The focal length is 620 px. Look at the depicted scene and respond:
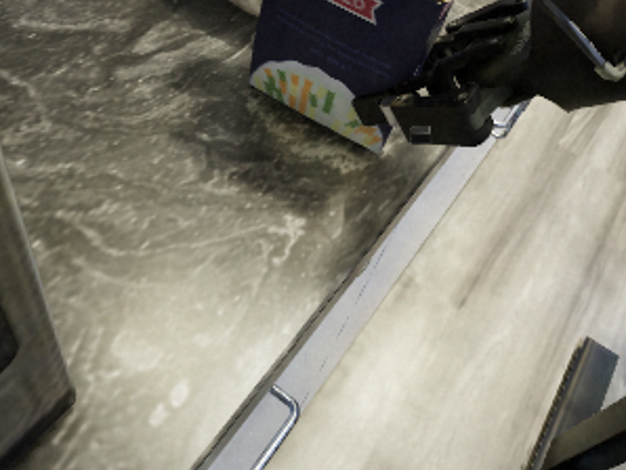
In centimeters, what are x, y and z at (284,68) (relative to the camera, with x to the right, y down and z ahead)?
(-1.9, -11.2, 41.2)

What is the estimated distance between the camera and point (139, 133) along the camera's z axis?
1.334ft

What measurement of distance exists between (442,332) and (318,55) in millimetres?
1078

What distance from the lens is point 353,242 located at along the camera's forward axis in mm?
391

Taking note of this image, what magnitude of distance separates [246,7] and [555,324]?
3.966ft

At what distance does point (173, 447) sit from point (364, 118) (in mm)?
226

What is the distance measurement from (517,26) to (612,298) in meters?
1.350

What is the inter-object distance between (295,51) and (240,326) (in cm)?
17.8

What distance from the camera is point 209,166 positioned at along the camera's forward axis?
0.402 meters

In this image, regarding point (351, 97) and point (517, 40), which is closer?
point (517, 40)

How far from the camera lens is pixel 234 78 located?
451mm

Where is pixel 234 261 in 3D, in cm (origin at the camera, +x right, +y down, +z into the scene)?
(-4.6, 1.5, 36.8)

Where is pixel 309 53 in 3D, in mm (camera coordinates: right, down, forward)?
(-2, -116, 391)

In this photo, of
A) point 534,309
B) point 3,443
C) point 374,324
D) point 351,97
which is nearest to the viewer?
point 3,443

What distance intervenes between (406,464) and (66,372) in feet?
3.423

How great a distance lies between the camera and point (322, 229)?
392 mm

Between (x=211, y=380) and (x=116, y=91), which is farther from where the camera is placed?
(x=116, y=91)

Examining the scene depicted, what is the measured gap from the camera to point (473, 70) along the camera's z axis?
33.9cm

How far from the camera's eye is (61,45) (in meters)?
0.436

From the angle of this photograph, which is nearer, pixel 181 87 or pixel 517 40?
pixel 517 40

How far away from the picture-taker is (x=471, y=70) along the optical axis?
34.1 cm

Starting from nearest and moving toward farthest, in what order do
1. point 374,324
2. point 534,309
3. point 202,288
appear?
point 202,288 → point 374,324 → point 534,309

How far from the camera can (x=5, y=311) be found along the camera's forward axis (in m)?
0.205
